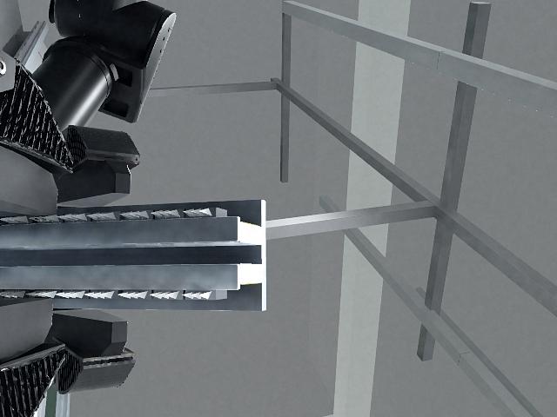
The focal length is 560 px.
Query: How far from the camera would you say the surface at column 230, row 297 is? Answer in feet.
Result: About 0.6 ft.
Query: How far does the surface at column 314, row 221 lie from the point of view of this shot? Answer in feet.
Result: About 5.1 ft.
Query: Depth of the surface at column 481, row 254 from the viewer? Answer in feet.
Result: About 4.8 ft.
Query: Along the viewing direction, how far away is the surface at column 365, row 40? Answer in feet.
Result: About 5.1 ft.
Query: Does the camera see the surface at column 419, row 46 from a shorter distance than the surface at column 465, row 367?
Result: Yes.
Query: I want to know how far the surface at column 352, row 214 is from the camera. Answer in feet.
Result: About 5.3 ft.
